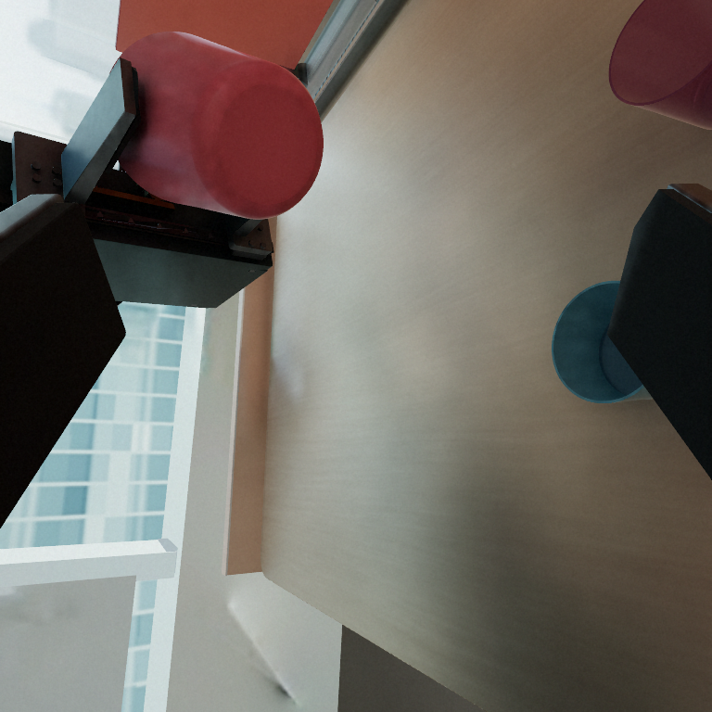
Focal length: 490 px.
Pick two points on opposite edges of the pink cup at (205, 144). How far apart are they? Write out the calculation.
True size ~ 6.4 cm
Edges: (186, 204), (237, 51)
Apparent size = sqrt((237 - 186)**2 + (204 - 51)**2) = 161 px
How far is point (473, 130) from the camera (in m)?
0.573
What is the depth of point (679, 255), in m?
0.063
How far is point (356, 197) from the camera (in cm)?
82.1
